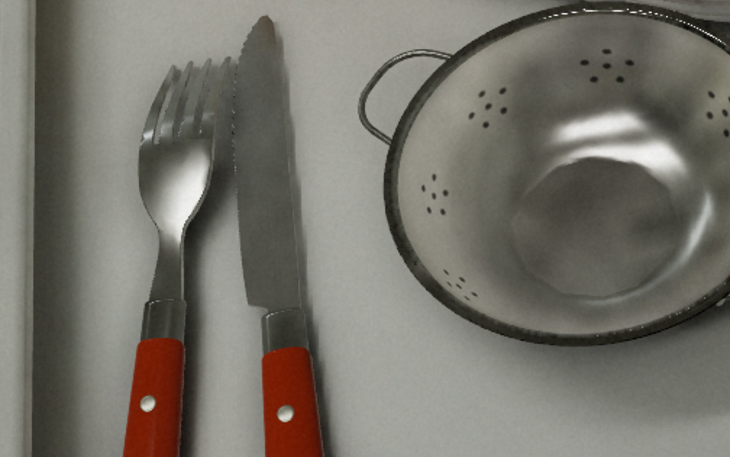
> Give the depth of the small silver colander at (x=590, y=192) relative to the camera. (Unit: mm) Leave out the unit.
370
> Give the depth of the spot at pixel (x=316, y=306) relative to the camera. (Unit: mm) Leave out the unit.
381
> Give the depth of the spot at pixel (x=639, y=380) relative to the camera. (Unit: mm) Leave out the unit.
348
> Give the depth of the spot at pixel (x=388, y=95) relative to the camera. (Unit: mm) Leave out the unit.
412
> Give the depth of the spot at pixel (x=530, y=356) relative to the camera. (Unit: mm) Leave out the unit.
358
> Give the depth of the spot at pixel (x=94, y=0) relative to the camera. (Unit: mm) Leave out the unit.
464
